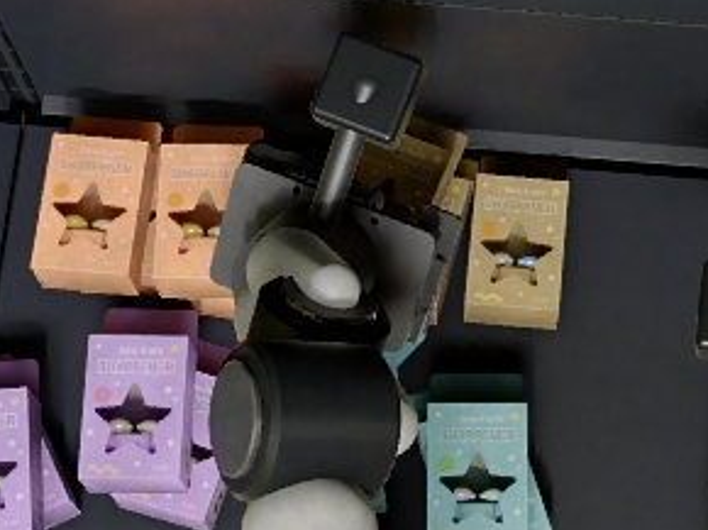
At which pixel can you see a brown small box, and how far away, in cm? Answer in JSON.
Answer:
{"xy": [499, 286], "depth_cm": 97.8}

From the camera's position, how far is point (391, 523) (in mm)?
969

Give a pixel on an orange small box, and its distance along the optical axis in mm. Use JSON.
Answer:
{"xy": [101, 201], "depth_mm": 1008}

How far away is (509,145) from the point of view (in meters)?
1.042

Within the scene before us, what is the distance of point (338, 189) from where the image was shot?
838 millimetres

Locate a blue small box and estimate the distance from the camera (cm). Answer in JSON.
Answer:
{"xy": [457, 516], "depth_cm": 91.1}

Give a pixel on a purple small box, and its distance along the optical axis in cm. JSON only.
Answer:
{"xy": [128, 433], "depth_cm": 93.2}

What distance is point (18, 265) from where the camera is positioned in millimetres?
1032

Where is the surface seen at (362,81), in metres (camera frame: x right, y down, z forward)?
(0.004, -0.082, 0.829)

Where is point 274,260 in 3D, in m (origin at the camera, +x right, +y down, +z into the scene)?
(-0.034, -0.002, 0.796)

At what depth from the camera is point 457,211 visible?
995mm

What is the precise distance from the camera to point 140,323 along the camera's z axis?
3.222 ft

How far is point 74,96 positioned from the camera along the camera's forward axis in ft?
3.498

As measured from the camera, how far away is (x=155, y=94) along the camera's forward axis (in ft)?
3.447
